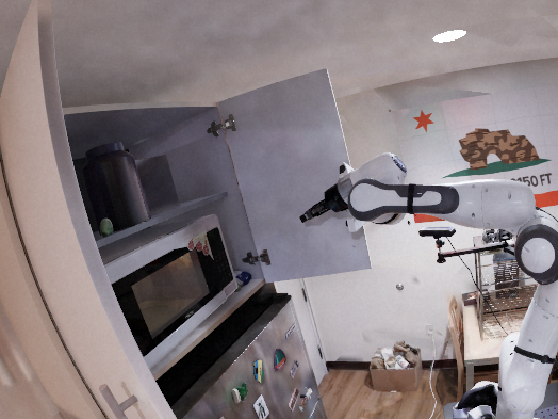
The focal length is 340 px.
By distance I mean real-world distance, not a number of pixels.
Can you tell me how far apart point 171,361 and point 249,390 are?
0.250m

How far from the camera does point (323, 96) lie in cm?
105.0

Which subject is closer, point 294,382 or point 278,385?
point 278,385

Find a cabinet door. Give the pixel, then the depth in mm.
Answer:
(108, 351), 340 mm

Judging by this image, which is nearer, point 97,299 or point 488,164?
point 97,299

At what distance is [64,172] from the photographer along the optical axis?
27.7 centimetres

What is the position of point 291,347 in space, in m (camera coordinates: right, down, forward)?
(0.039, 0.491, 1.132)

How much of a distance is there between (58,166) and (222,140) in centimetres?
95.1

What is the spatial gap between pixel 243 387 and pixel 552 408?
1038 millimetres

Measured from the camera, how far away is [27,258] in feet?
1.774

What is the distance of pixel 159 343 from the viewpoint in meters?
0.785

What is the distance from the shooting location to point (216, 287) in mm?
1060

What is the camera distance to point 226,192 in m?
1.238

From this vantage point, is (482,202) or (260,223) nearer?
(482,202)

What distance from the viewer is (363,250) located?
3.655 feet

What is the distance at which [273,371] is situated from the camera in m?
1.009

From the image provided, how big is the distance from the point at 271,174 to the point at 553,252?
89.4cm

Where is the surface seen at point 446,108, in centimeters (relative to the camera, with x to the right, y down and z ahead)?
(120.2, -75.5, 215.6)
